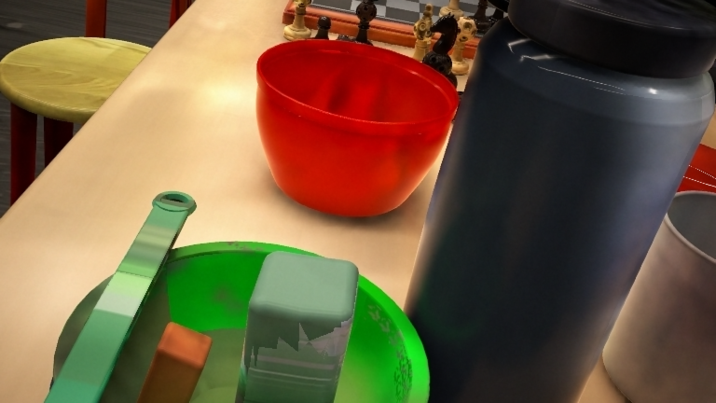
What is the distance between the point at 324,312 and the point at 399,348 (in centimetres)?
8.0

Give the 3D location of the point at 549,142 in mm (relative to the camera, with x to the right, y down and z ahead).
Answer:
(65, -20, 253)

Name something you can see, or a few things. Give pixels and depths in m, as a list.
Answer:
- green utensil (106, 326): 0.280 m
- rounded rectangular block (310, 304): 0.246 m
- red bowl (351, 145): 0.456 m
- orange block (179, 360): 0.276 m

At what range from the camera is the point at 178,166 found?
521mm

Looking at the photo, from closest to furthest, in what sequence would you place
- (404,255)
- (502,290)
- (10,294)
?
(502,290), (10,294), (404,255)

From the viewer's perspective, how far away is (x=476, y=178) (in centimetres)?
27.8

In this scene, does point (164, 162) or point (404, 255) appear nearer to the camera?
point (404, 255)

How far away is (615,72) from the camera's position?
0.808 feet

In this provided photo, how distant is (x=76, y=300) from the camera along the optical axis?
39.0cm

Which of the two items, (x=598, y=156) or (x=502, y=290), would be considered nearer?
(x=598, y=156)

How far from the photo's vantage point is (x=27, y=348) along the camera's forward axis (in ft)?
1.169

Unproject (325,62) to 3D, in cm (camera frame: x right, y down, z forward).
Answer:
(-2.4, -10.4, 56.2)

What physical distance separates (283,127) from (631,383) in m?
0.249

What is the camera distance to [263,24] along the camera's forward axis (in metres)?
0.798

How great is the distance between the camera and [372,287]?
13.33 inches

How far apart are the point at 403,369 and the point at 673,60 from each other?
15.6 centimetres

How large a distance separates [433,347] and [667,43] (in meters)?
0.152

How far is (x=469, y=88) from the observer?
28.3 centimetres
